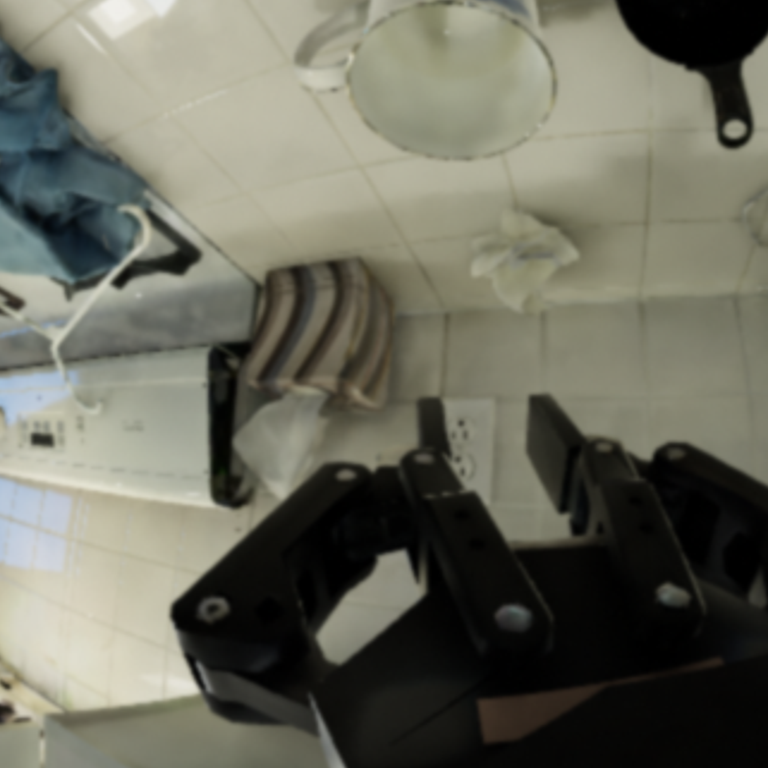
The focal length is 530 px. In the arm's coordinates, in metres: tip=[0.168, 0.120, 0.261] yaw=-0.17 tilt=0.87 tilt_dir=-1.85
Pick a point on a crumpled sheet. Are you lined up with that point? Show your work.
Crumpled sheet: pixel (513, 266)
Where the gripper would land, going straight down: (483, 16)
Error right in the picture ≈ 0.059 m
Error up in the picture ≈ -0.247 m
Picture right, in the arm's axes = (cos(yaw), sin(yaw)) = (cos(-0.17), sin(-0.17)) = (0.986, -0.169)
Picture up, in the arm's axes = (-sin(yaw), cos(yaw)) = (0.169, 0.986)
Move = error right × picture right + error up × picture up = 0.059 × (0.986, -0.169) + (-0.247) × (0.169, 0.986) = (0.016, -0.254) m
New position = tip + move = (0.168, 0.120) + (0.016, -0.254) = (0.184, -0.134) m
Length of the move = √(0.016² + (-0.254)²) = 0.255 m
Lined up (within 0.02 m)? 0.255 ≥ 0.02, so no
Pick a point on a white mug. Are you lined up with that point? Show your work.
White mug: pixel (427, 22)
Where the gripper would land, going straight down: (483, 16)
Error right in the picture ≈ -0.031 m
Error up in the picture ≈ -0.007 m
Picture right, in the arm's axes = (cos(yaw), sin(yaw)) = (cos(-0.17), sin(-0.17)) = (0.986, -0.169)
Picture up, in the arm's axes = (-sin(yaw), cos(yaw)) = (0.169, 0.986)
Move = error right × picture right + error up × picture up = -0.031 × (0.986, -0.169) + (-0.007) × (0.169, 0.986) = (-0.032, -0.002) m
New position = tip + move = (0.168, 0.120) + (-0.032, -0.002) = (0.136, 0.118) m
Length of the move = √((-0.032)² + (-0.002)²) = 0.032 m
Lined up (within 0.02 m)? 0.032 ≥ 0.02, so no
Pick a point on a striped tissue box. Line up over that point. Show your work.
Striped tissue box: pixel (333, 328)
Where the gripper would land, going straight down: (483, 16)
Error right in the picture ≈ -0.104 m
Error up in the picture ≈ -0.288 m
Picture right, in the arm's axes = (cos(yaw), sin(yaw)) = (cos(-0.17), sin(-0.17)) = (0.986, -0.169)
Picture up, in the arm's axes = (-sin(yaw), cos(yaw)) = (0.169, 0.986)
Move = error right × picture right + error up × picture up = -0.104 × (0.986, -0.169) + (-0.288) × (0.169, 0.986) = (-0.151, -0.266) m
New position = tip + move = (0.168, 0.120) + (-0.151, -0.266) = (0.017, -0.146) m
Length of the move = √((-0.151)² + (-0.266)²) = 0.306 m
Lined up to begin with (within 0.02 m)? 0.306 ≥ 0.02, so no
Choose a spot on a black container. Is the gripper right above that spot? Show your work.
Black container: pixel (714, 13)
Where the gripper would land, going straight down: (483, 16)
Error right in the picture ≈ 0.126 m
Error up in the picture ≈ 0.038 m
Picture right, in the arm's axes = (cos(yaw), sin(yaw)) = (cos(-0.17), sin(-0.17)) = (0.986, -0.169)
Picture up, in the arm's axes = (-sin(yaw), cos(yaw)) = (0.169, 0.986)
Move = error right × picture right + error up × picture up = 0.126 × (0.986, -0.169) + 0.038 × (0.169, 0.986) = (0.131, 0.016) m
New position = tip + move = (0.168, 0.120) + (0.131, 0.016) = (0.299, 0.136) m
Length of the move = √(0.131² + 0.016²) = 0.132 m
Lined up (within 0.02 m)? 0.132 ≥ 0.02, so no
